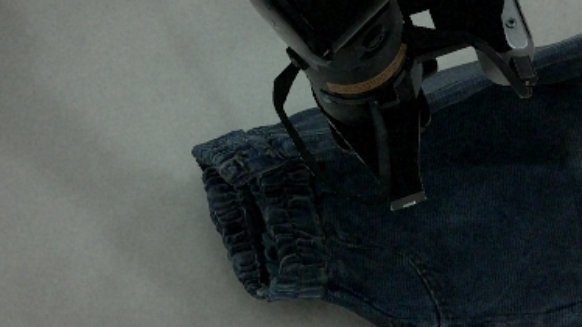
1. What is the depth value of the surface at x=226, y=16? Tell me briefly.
Roughly 46.1 in.
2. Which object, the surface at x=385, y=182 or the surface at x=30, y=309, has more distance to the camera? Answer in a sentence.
The surface at x=30, y=309 lies farther out.
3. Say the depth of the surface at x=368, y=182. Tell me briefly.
About 43.1 in from the camera.
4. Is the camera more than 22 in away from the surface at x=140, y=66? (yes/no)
yes
